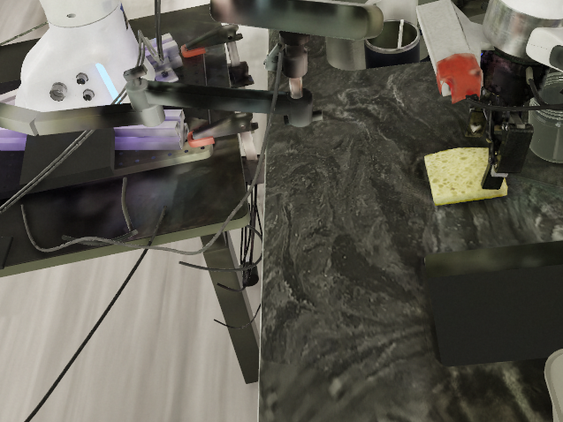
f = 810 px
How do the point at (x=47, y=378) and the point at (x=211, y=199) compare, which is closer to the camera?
point at (x=211, y=199)
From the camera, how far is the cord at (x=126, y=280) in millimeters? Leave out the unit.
1076
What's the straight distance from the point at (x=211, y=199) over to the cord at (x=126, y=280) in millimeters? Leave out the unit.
177
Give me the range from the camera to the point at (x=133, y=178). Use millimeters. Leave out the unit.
1230
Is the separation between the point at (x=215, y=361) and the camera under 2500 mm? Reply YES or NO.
YES
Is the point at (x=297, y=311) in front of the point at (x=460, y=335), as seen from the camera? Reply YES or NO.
YES
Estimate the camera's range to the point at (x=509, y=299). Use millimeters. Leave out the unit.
1088
